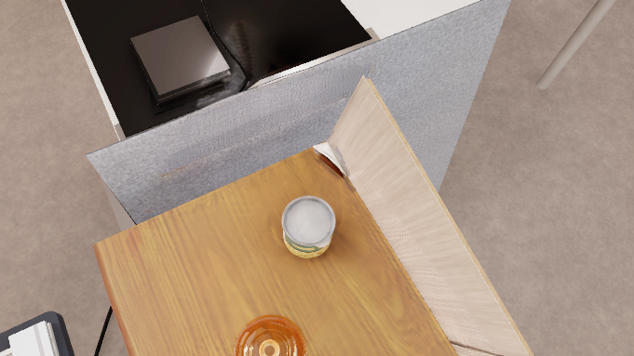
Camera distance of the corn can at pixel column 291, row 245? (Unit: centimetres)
59.7 cm
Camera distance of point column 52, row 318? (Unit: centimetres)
61.5 cm
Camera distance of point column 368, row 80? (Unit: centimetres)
48.8 cm
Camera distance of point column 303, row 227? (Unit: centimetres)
58.9 cm
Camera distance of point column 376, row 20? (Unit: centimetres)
79.5 cm
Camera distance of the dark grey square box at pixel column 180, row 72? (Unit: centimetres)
70.7 cm
